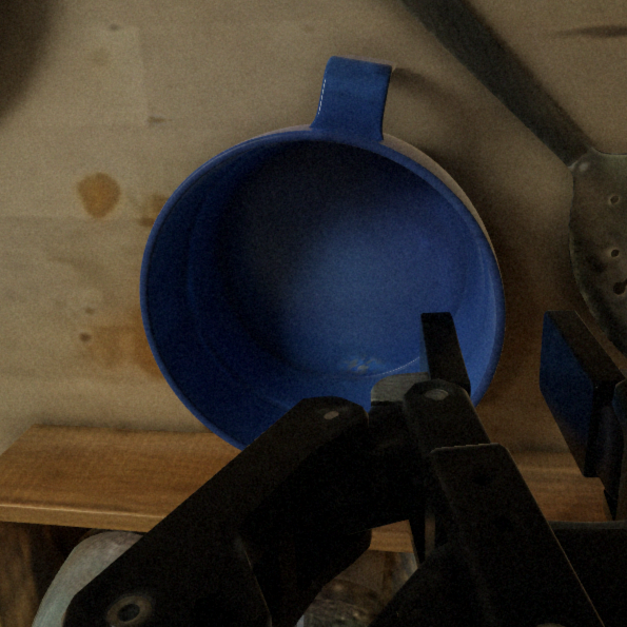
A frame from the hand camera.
| farther of the slotted metal spoon @ 624,178 and the point at 566,461 | the point at 566,461 |
| the point at 437,620 observed depth | 0.081 m |
| farther from lens, the point at 583,152 or the point at 14,424 | the point at 14,424 |
